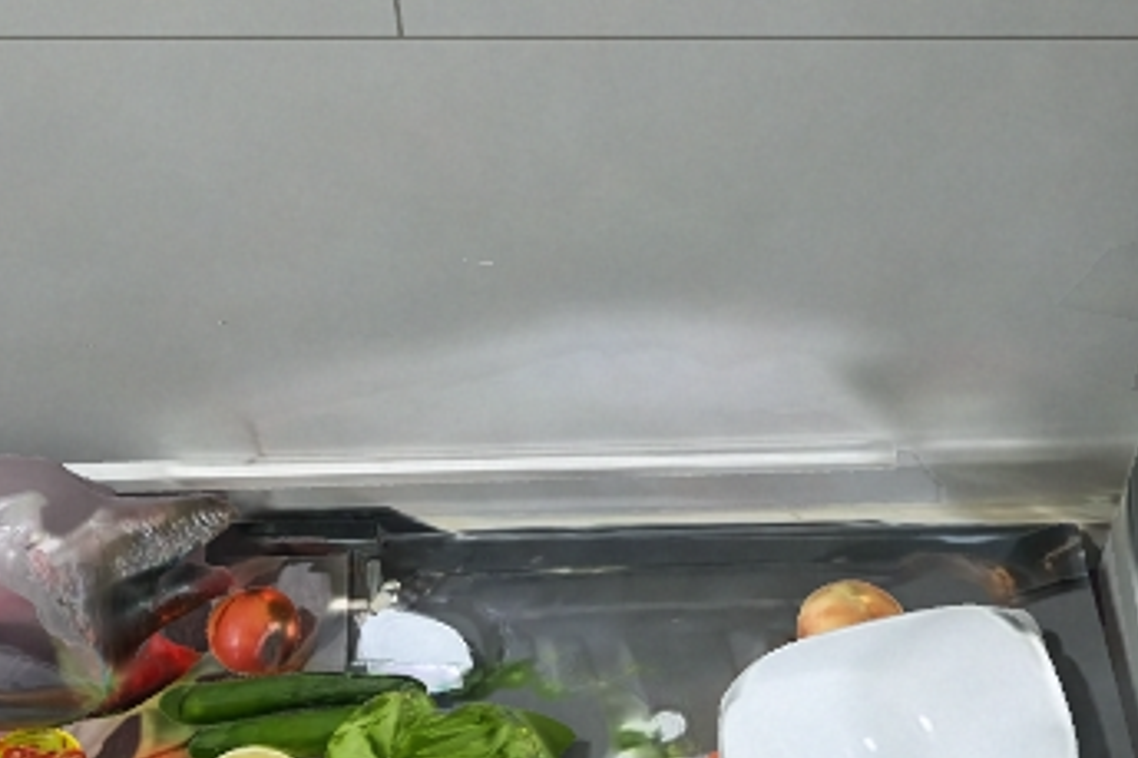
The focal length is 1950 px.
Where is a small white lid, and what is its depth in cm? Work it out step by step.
Pixel: (405, 650)
Opposite edges: (361, 628), (469, 670)
Apparent span = sqrt((469 - 361)^2 + (670 - 628)^2) = 116 px
Physical span ≈ 9.0 cm
Depth = focal length * physical span / apparent span = 1950 * 9.0 / 116 = 151.3 cm
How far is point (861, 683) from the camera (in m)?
1.362
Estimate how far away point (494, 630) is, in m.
1.498
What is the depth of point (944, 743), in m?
1.339
